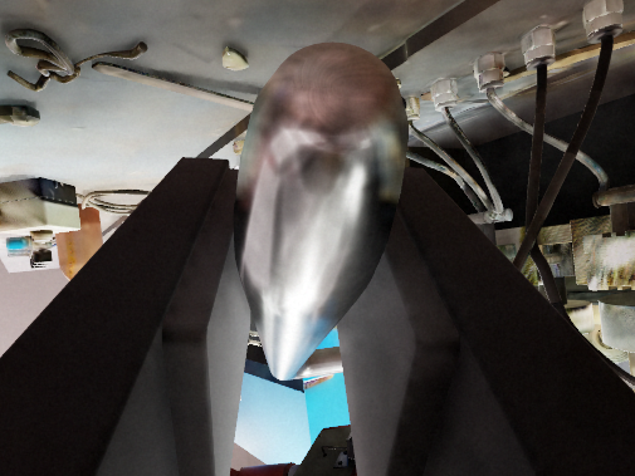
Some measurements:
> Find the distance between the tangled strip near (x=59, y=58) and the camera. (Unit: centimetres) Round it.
27 centimetres
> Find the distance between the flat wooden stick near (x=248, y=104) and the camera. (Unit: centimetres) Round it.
38 centimetres
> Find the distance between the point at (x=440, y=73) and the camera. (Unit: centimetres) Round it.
37 centimetres
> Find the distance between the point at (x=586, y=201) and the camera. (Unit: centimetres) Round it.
55 centimetres
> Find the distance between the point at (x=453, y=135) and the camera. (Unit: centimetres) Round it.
58 centimetres
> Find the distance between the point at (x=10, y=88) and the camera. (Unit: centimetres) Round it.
31 centimetres
